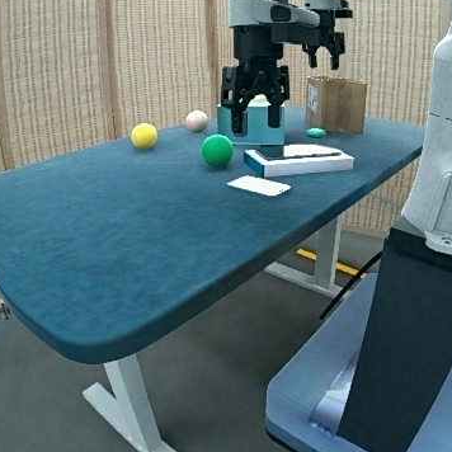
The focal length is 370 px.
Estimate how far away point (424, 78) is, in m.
1.532
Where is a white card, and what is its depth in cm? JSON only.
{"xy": [257, 183], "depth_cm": 61.5}
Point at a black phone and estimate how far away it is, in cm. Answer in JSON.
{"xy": [299, 154], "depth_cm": 68.3}
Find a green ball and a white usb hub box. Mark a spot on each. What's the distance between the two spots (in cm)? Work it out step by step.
Green ball: pixel (224, 152), depth ≈ 68.0 cm
White usb hub box: pixel (333, 164), depth ≈ 69.1 cm
Difference across the image ≈ 20.9 cm
Depth difference = 69.1 − 68.0 = 1.1 cm
Straight-line distance = √(difference across the image² + depth difference²) = √(20.9² + 1.1²) = 20.9 cm
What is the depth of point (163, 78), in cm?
152.0
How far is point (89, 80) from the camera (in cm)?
134.4
